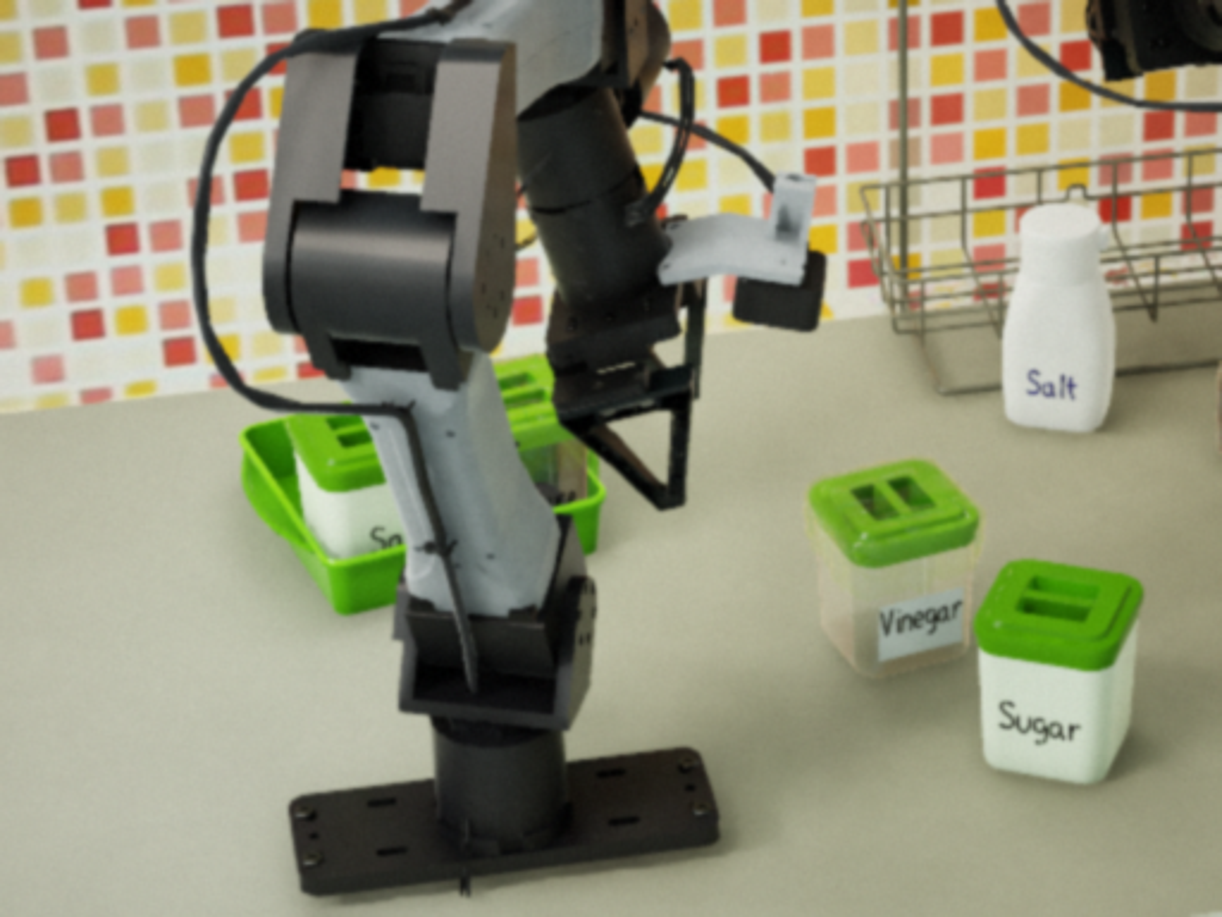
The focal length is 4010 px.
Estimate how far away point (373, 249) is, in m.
1.62
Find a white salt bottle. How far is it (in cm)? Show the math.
Location: (1070, 364)
Opposite edges: (1002, 349), (1114, 349)
Apparent span = 1114 - 1002 = 112 px
Actual span ≈ 6.1 cm
Depth = focal length × actual span / apparent span = 4010 × 6.1 / 112 = 218.4 cm
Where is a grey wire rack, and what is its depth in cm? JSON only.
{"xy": [903, 287], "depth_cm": 233.4}
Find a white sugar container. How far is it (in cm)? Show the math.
Location: (1046, 739)
Opposite edges: (981, 707), (1131, 700)
Apparent span = √((1131 - 981)² + (707 - 700)²) = 150 px
Actual span ≈ 7.6 cm
Depth = focal length × actual span / apparent span = 4010 × 7.6 / 150 = 203.2 cm
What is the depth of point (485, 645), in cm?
183.7
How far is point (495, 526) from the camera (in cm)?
176.5
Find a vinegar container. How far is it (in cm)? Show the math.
Location: (879, 521)
Opposite edges: (884, 461), (921, 665)
Apparent span = √((921 - 884)² + (665 - 461)²) = 207 px
Actual span ≈ 10.5 cm
Depth = focal length × actual span / apparent span = 4010 × 10.5 / 207 = 203.4 cm
